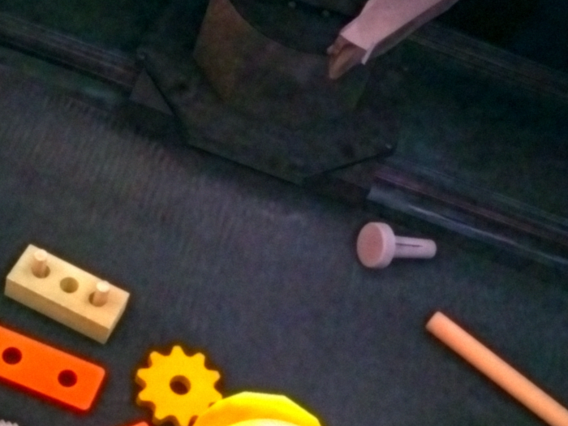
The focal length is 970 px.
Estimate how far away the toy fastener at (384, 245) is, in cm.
73.4
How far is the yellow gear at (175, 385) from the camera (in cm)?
62.0
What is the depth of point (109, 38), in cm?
76.5
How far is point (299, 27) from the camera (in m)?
0.654
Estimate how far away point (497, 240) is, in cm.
74.5
